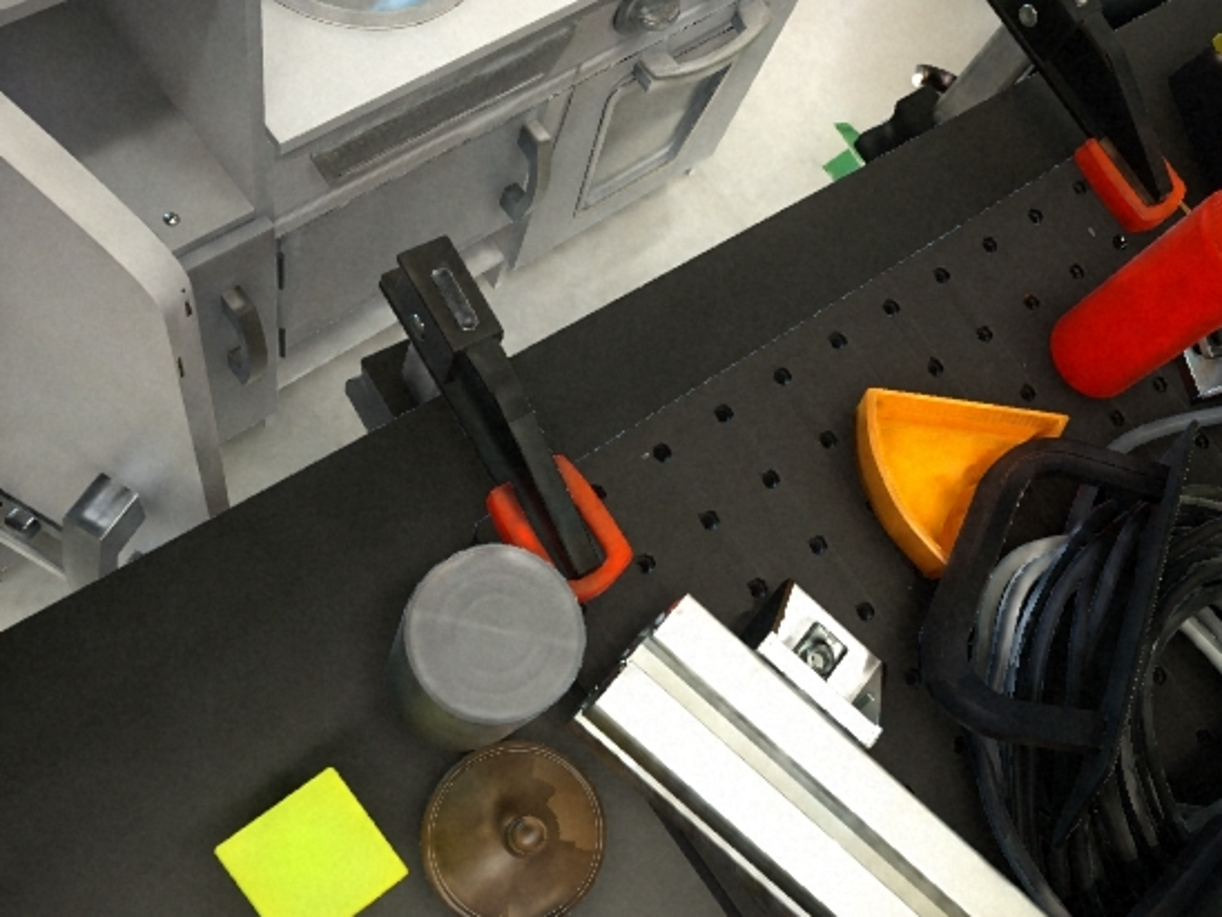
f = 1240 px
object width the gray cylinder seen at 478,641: 1.7in
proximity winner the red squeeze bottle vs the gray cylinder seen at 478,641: the gray cylinder
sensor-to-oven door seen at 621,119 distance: 40.0in
